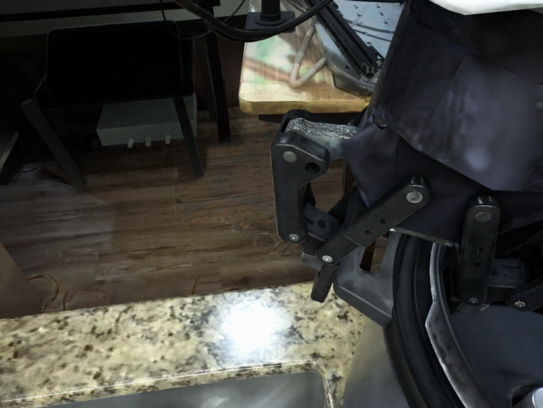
| the point at (394, 265) distance from lens | 22 cm |
| the point at (346, 47) camera distance | 61 cm |
| straight-line distance the point at (521, 387) to the point at (394, 265) | 15 cm |
| depth reading for the point at (437, 206) | 16 cm |
| depth at the point at (466, 267) | 17 cm |
| range the point at (327, 334) to the point at (346, 47) | 41 cm |
| the point at (521, 387) depth | 28 cm |
